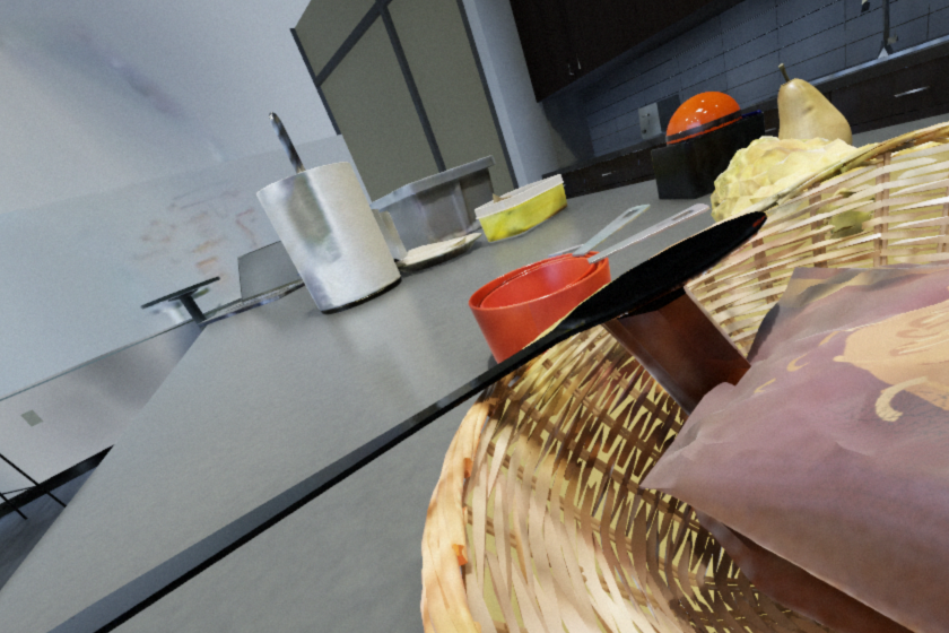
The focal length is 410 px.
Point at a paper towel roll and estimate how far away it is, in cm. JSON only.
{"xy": [332, 243], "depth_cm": 65.3}
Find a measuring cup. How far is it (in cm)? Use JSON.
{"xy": [643, 208], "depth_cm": 29.8}
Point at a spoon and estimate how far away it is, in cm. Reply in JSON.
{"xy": [602, 308], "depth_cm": 11.8}
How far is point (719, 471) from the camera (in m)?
0.065
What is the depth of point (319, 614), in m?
0.145
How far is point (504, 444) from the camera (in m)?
0.097
